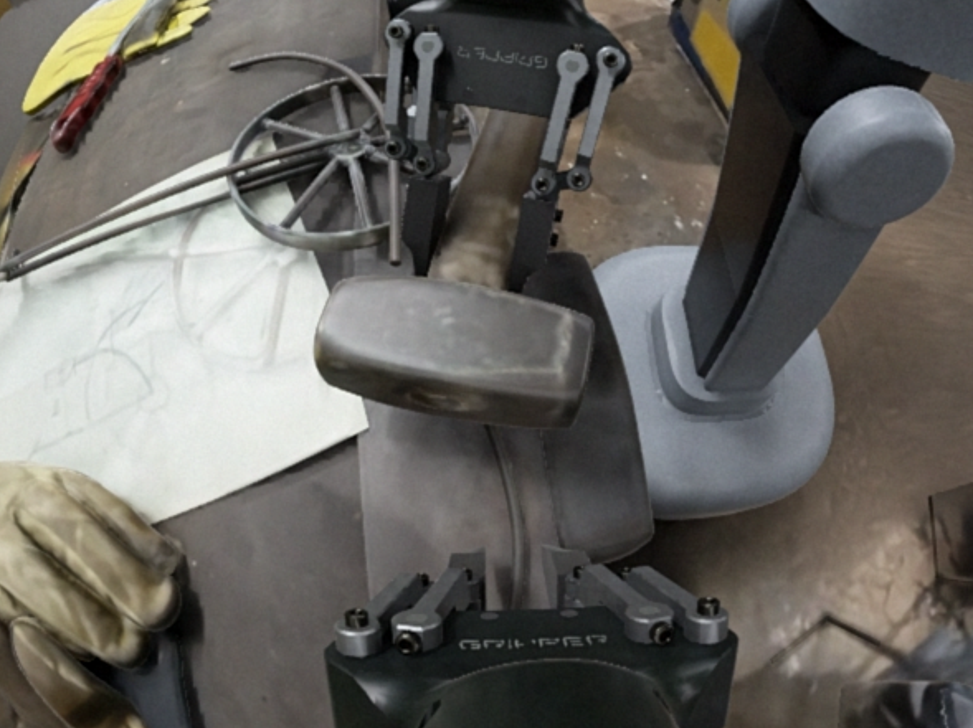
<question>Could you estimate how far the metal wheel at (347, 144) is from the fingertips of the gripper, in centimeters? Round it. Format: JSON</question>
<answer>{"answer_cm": 25}</answer>
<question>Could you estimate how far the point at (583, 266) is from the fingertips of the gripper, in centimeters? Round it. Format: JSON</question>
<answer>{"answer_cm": 16}</answer>
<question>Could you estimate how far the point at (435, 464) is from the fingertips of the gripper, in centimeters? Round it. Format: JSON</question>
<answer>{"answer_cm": 5}</answer>
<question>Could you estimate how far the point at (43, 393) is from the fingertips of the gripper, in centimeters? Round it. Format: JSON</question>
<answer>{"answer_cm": 30}</answer>
